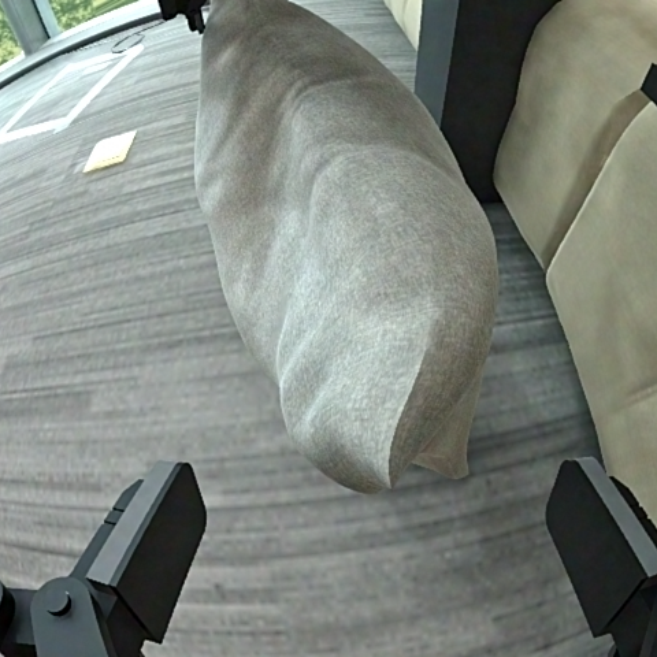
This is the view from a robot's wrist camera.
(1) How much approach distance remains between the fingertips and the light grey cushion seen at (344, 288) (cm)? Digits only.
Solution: 4.9
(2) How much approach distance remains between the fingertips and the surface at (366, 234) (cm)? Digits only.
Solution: 5.4
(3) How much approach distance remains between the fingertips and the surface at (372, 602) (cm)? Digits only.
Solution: 16.6
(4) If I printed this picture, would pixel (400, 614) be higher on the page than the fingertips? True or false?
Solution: False.
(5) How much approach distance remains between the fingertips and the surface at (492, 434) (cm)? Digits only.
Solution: 31.0
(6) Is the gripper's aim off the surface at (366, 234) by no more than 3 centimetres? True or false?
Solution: False.
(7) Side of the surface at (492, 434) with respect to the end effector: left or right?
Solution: right
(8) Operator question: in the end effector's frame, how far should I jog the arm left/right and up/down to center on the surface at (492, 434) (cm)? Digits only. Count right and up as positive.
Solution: (14.9, -21.5)
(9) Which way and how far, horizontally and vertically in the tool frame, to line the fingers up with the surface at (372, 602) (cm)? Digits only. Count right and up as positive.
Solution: (0.3, -34.9)
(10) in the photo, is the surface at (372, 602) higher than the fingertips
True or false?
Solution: False.
